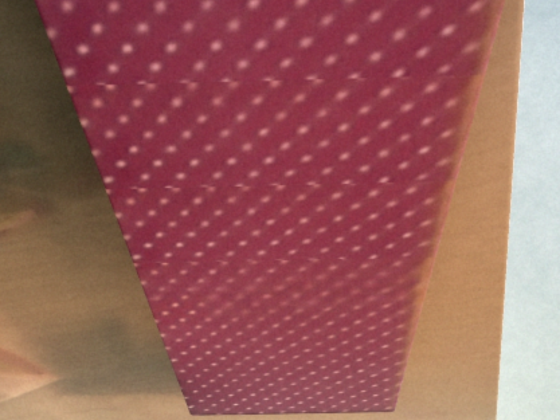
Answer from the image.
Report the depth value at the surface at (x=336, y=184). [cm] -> 11.1 centimetres.
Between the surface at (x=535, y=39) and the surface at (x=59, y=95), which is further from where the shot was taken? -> The surface at (x=535, y=39).
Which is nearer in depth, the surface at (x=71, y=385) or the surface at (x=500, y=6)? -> The surface at (x=500, y=6).
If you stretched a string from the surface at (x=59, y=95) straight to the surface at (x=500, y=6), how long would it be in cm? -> 9.2 centimetres.
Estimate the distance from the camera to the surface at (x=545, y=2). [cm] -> 74.0 centimetres.
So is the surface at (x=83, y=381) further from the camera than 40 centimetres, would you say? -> No.
